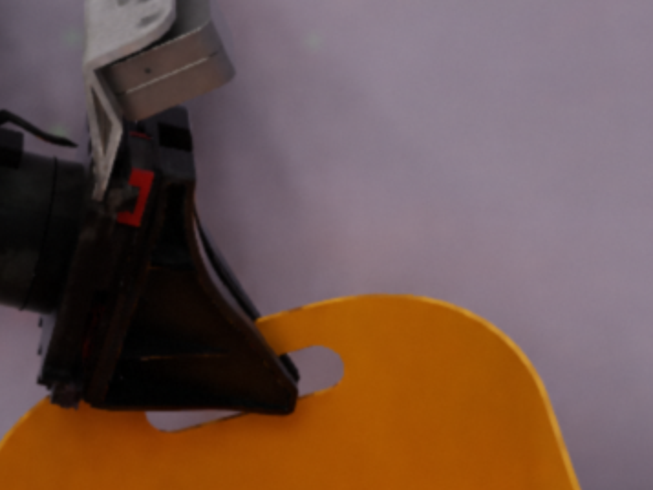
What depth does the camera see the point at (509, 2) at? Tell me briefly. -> Approximately 80.8 centimeters.
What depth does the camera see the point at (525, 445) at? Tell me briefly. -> Approximately 80.2 centimeters.
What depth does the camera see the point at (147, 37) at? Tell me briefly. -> Approximately 71.6 centimeters.
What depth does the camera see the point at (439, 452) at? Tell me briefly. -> Approximately 84.5 centimeters.
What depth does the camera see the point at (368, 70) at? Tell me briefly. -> Approximately 82.5 centimeters.
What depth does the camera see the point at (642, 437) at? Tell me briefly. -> Approximately 93.1 centimeters.
